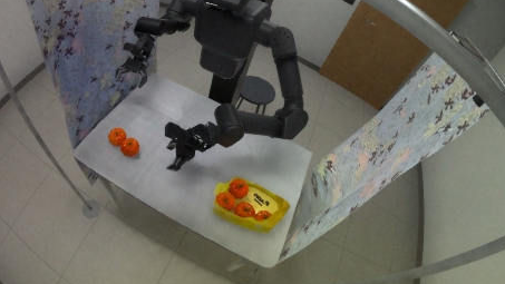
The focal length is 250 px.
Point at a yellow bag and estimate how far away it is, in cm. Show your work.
Location: (261, 196)
Edges: (214, 190), (281, 219)
Span in the image = √((281 − 214)² + (219 − 190)²) = 73 px
Real span ≈ 29.6 cm
Distance = focal length × real span ÷ span in the image = 250 × 29.6 ÷ 73 = 101.4 cm
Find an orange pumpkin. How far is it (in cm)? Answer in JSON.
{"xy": [244, 207], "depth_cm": 96.8}
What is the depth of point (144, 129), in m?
1.10
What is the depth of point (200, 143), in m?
0.89
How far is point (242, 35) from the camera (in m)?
0.80
